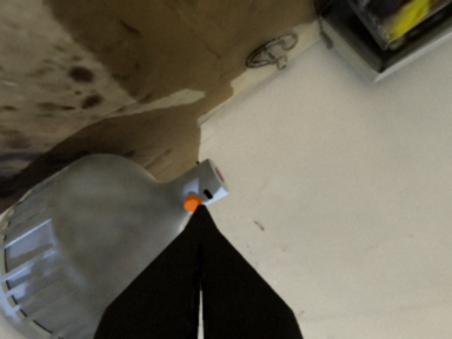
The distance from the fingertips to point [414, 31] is 14.6 cm.
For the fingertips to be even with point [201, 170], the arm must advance 1.7 cm.
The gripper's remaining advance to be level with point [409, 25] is 2.3 cm.
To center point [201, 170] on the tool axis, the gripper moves 0.0 cm to the right and 2.1 cm up.
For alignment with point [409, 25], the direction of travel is right.
